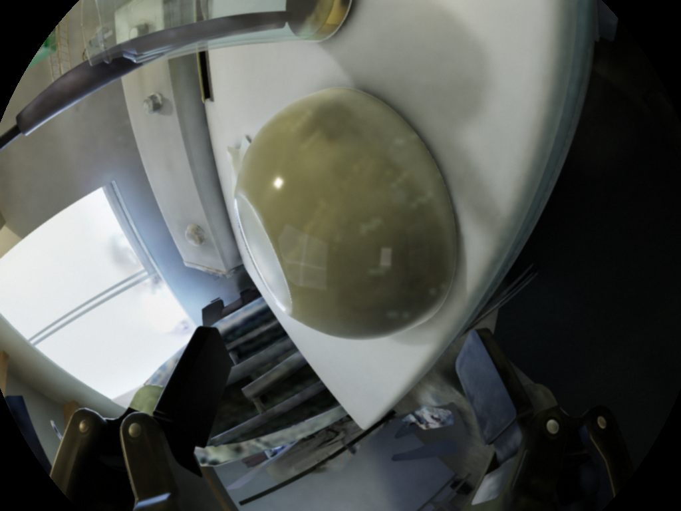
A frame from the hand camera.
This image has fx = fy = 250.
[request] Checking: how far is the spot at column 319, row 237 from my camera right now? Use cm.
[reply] ~8.0 cm
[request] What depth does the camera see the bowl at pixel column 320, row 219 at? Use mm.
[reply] ~78 mm
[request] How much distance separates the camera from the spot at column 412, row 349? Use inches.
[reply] ~5.5 in
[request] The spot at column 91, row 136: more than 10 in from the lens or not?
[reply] yep
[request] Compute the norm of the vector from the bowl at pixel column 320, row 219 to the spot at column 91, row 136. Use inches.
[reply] ~36.4 in
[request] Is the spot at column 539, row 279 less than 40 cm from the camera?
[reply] nope
